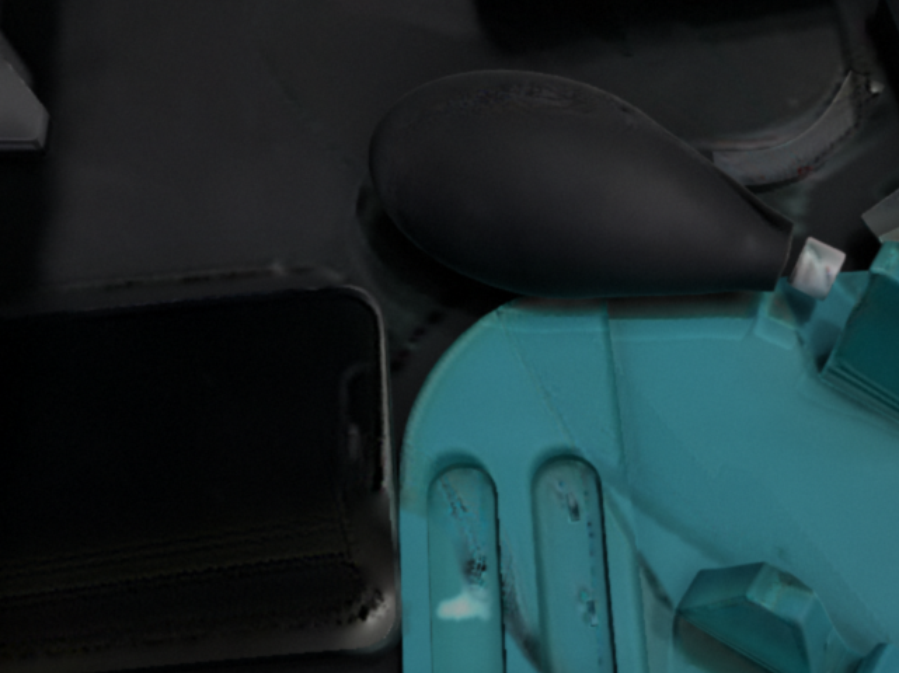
Can you estimate how wide the black air blower at (x=543, y=187) actually is?
Answer: Roughly 4.1 cm.
Roughly how long would you say the black air blower at (x=543, y=187) is?
Answer: That's around 8.2 cm.
Now determine: the teal stands at (x=795, y=628) or the black phone at (x=160, y=431), which is farther from the camera?
Answer: The farther one is the black phone.
